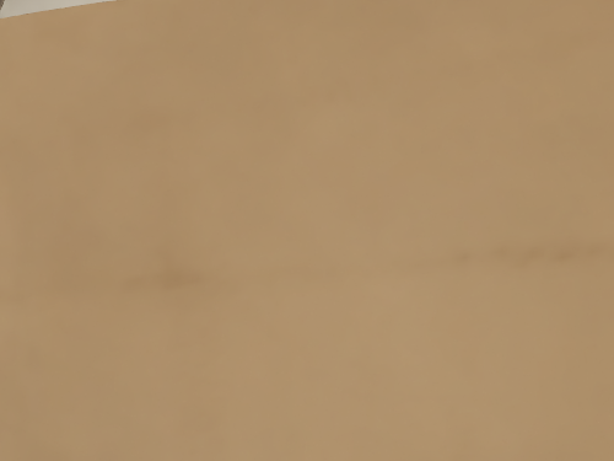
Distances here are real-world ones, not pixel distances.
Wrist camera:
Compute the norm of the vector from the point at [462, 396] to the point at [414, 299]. 1.2 centimetres
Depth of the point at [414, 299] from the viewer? 12.8 centimetres
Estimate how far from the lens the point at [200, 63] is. 11.6 centimetres
